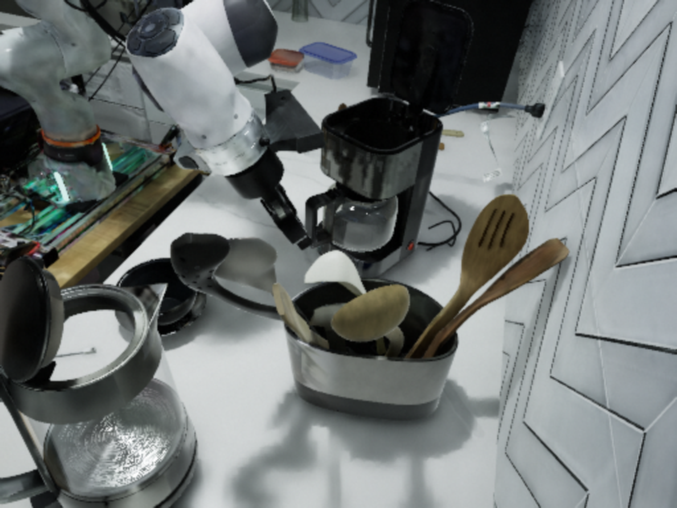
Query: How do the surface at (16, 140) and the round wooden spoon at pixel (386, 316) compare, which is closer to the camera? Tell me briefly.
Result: I'd say the round wooden spoon at pixel (386, 316).
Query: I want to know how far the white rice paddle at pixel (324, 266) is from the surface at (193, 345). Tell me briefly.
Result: The distance is about 27.0 cm.
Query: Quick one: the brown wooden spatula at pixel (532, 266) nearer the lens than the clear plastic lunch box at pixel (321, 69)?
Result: Yes
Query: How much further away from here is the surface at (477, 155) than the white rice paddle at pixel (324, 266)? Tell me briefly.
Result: Approximately 64.3 cm.
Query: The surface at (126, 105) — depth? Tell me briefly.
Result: Looks like 174.1 cm.
